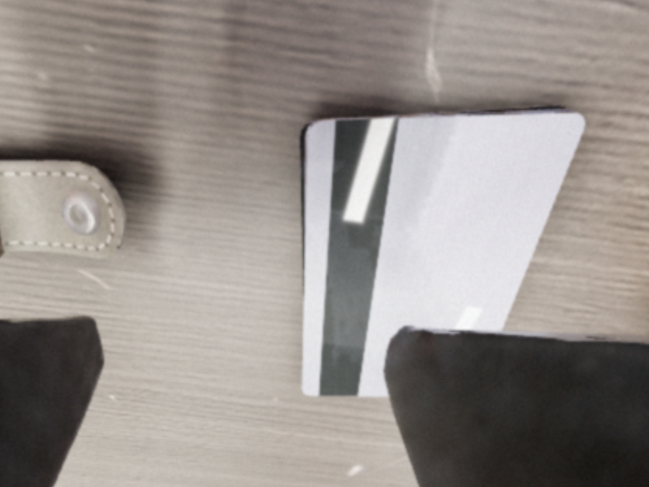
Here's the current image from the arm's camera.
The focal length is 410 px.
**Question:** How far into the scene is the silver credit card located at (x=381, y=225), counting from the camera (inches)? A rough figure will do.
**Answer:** around 4 inches

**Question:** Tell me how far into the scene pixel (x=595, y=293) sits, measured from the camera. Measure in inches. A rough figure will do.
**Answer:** around 5 inches

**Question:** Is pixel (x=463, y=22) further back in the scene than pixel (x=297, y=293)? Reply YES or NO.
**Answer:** NO

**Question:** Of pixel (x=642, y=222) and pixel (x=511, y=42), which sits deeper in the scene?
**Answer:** pixel (x=642, y=222)

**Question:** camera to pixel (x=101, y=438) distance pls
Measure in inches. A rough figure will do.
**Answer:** around 6 inches

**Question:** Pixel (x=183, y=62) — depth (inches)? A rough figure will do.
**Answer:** around 3 inches

